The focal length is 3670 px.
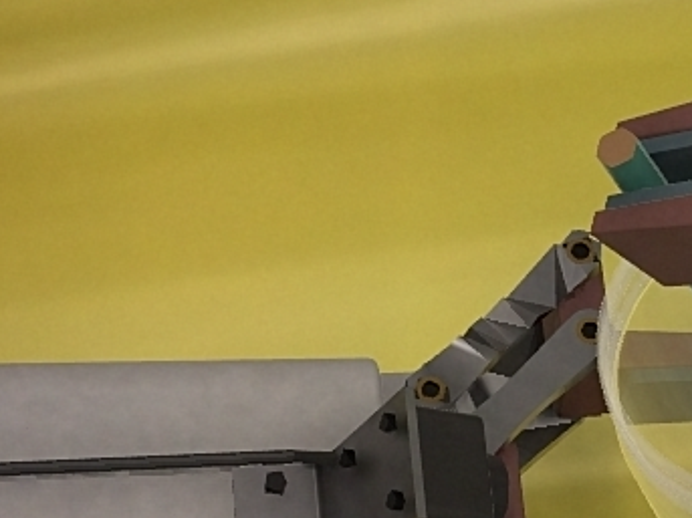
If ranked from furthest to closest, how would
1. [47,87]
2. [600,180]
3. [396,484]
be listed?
[47,87]
[600,180]
[396,484]

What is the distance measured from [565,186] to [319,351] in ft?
0.233

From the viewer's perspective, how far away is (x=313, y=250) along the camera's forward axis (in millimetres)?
892

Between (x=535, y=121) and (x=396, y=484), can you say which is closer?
(x=396, y=484)

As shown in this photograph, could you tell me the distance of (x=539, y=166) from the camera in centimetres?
88.5

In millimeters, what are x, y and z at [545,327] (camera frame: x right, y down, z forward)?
(42, 14, 765)

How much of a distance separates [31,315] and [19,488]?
0.203 m

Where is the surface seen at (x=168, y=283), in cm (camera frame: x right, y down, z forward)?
(-4.3, 0.6, 90.0)

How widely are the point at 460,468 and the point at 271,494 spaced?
4.3 cm

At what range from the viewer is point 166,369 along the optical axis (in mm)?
723

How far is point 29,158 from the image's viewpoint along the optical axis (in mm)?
928

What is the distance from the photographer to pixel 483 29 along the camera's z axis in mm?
907

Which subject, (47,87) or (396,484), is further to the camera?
(47,87)

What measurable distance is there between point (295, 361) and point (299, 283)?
16.2 centimetres

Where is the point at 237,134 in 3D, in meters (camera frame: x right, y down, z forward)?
(-0.027, -0.031, 0.914)

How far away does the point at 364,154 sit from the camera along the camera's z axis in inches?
35.46

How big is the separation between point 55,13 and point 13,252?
0.069m

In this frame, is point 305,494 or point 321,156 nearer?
point 305,494

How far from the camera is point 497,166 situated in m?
0.888

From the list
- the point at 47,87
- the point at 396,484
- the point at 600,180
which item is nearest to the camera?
the point at 396,484

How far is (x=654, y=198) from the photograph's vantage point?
603 millimetres

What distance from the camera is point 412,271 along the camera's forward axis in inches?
34.72
